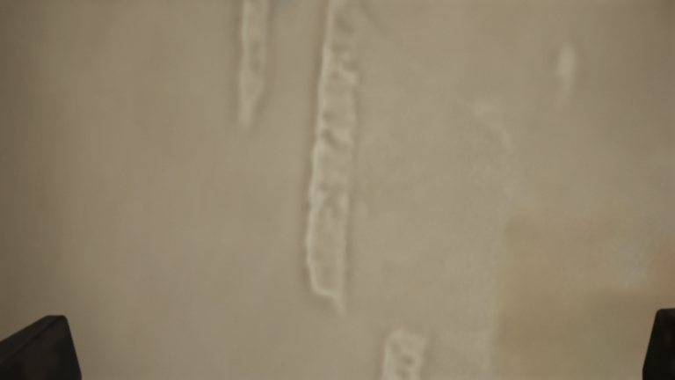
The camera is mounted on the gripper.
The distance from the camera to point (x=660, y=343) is 11 cm.
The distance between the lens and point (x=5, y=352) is 10 cm.
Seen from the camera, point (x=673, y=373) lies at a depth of 11 cm.
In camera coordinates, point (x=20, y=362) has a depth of 10 cm.
